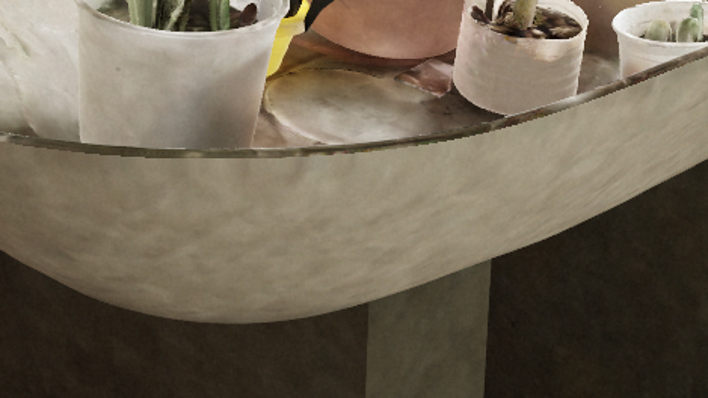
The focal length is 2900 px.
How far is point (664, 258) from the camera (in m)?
2.308
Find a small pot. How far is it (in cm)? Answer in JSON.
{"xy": [503, 68], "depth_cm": 191.1}
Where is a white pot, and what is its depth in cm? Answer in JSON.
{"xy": [133, 71], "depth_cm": 174.3}
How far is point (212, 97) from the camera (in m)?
1.756
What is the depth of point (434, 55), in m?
1.995
